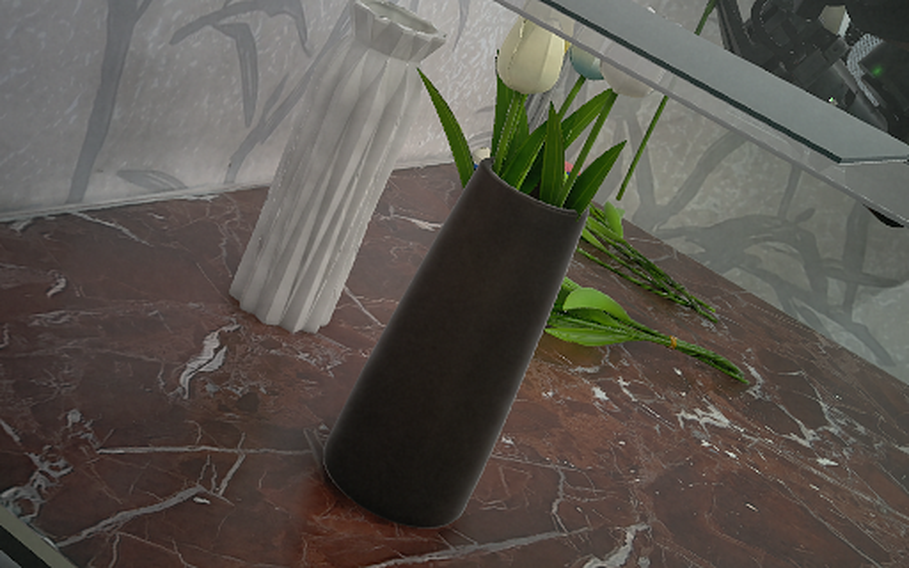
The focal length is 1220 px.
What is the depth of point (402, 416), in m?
0.71
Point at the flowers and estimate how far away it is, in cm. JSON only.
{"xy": [569, 313], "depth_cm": 114.9}
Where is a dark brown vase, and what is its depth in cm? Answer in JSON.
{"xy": [492, 299], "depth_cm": 68.4}
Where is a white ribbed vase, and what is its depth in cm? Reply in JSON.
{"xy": [343, 174], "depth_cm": 85.2}
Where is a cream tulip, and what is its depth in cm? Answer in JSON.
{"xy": [540, 55], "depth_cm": 65.0}
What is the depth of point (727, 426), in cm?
109.7
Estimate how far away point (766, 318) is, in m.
1.46
